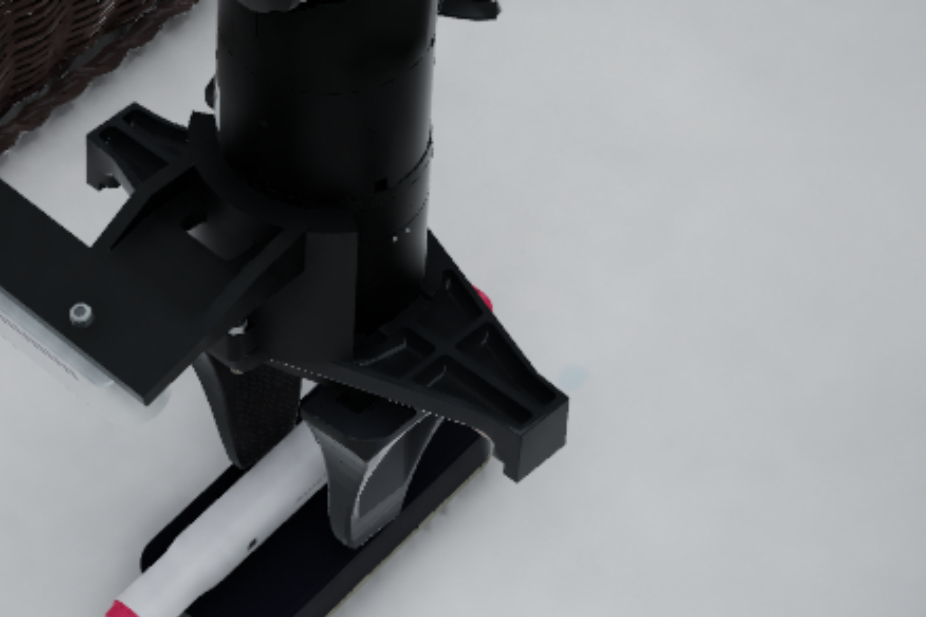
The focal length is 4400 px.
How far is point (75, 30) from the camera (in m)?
1.38
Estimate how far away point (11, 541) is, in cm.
130.5
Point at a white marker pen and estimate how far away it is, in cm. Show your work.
Pixel: (239, 533)
Endpoints: (245, 473), (287, 518)
Apparent span = √((287 - 245)² + (518 - 473)²) = 62 px
Actual span ≈ 1.8 cm
Distance from the camera = focal length · actual span / apparent span = 4400 · 1.8 / 62 = 127.7 cm
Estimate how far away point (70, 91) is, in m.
1.39
